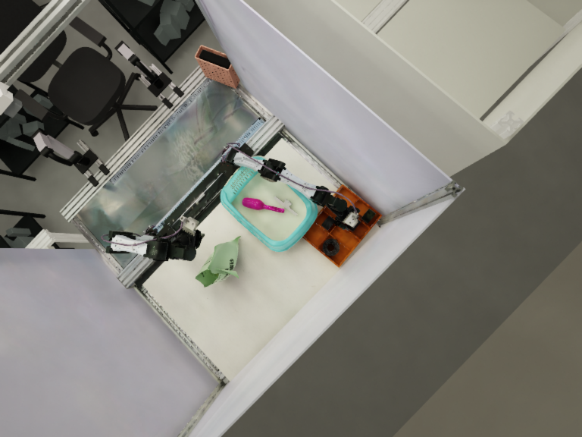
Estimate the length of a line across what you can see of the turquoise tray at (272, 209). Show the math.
Physical size ≈ 47.8 cm
Edge pixels: (231, 175), (303, 235)
Size in the image = √((303 - 231)² + (235 - 175)²) = 94 px
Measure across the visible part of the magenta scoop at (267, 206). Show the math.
Physical size ≈ 23.0 cm
Edge pixels: (242, 201), (284, 210)
Size in the image = √((284 - 242)² + (210 - 201)²) = 43 px
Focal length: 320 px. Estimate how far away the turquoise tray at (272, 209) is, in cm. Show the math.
Depth = focal length × physical size / size in the image = 320 × 47.8 / 94 = 162.7 cm
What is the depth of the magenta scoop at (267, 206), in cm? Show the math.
Depth = focal length × physical size / size in the image = 320 × 23.0 / 43 = 171.2 cm
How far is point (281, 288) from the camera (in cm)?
168.8
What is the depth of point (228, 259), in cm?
155.4
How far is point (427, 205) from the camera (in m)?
0.913
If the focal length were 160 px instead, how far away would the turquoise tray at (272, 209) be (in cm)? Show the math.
Depth = focal length × physical size / size in the image = 160 × 47.8 / 94 = 81.4 cm
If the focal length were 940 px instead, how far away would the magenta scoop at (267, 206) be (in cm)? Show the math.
Depth = focal length × physical size / size in the image = 940 × 23.0 / 43 = 502.8 cm
